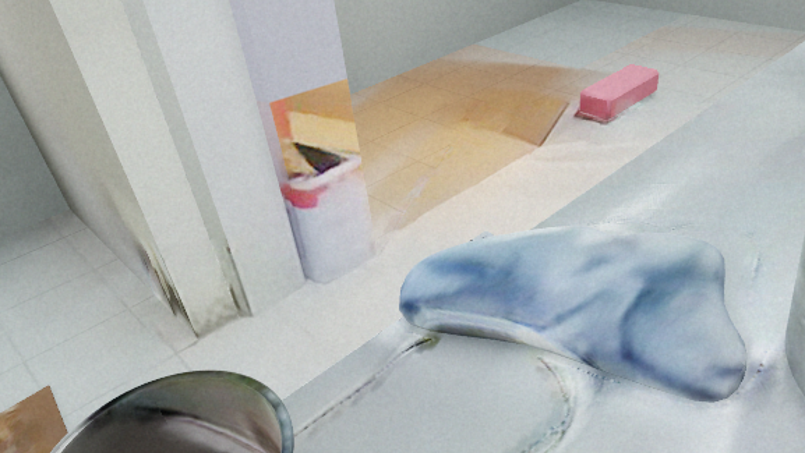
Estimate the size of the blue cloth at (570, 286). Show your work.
Actual size ≈ 21.7 cm
Edges: (439, 252), (737, 330)
Size in the image = √((737 - 439)² + (330 - 252)²) = 308 px
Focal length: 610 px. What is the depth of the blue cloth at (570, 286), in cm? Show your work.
Depth = focal length × actual size / size in the image = 610 × 21.7 / 308 = 43.0 cm
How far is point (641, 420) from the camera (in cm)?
38.0
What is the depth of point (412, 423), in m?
0.39
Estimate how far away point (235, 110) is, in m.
1.51
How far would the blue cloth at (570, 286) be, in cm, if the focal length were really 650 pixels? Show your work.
Depth = focal length × actual size / size in the image = 650 × 21.7 / 308 = 45.8 cm
